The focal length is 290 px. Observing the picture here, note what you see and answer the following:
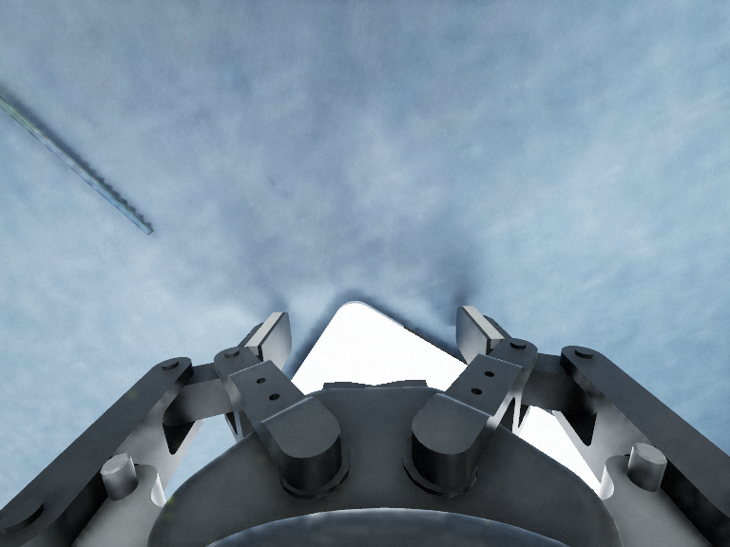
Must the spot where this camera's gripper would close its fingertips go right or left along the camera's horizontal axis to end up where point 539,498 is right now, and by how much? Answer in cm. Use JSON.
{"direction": "right", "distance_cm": 2.7}

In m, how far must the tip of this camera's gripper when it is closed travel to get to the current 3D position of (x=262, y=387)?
0.08

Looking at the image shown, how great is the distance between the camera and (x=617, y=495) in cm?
5.7

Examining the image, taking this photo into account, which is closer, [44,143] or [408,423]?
[408,423]

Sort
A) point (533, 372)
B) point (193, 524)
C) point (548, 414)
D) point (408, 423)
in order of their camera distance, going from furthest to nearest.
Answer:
point (548, 414), point (533, 372), point (408, 423), point (193, 524)

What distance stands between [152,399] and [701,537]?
12.2 cm

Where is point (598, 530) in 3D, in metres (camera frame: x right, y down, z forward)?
(0.038, 0.041, 0.046)

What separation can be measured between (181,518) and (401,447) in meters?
0.04

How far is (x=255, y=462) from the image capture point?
6.0 cm

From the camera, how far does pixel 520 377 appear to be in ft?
0.26

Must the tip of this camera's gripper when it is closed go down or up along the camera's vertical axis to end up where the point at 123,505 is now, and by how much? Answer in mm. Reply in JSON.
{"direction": "down", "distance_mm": 22}

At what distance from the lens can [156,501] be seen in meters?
0.06

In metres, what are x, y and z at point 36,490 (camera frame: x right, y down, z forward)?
(-0.063, 0.042, 0.055)

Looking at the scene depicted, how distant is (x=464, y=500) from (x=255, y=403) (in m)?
0.05

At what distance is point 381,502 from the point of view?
51 mm

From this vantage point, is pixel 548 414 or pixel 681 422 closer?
pixel 681 422

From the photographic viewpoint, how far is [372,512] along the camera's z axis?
0.085 feet

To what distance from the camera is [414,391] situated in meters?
0.08

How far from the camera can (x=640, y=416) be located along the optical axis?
0.07 meters

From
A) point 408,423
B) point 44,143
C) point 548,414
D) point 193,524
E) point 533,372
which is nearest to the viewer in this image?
point 193,524

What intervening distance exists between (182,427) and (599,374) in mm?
131

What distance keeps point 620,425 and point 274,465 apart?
8.1 cm

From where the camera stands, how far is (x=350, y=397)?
3.10 inches

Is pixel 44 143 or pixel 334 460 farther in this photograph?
pixel 44 143

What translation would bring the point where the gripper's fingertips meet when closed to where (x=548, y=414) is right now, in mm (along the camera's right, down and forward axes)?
(99, 53, 8)

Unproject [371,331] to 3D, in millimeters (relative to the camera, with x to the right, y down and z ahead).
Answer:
(3, 29, 142)
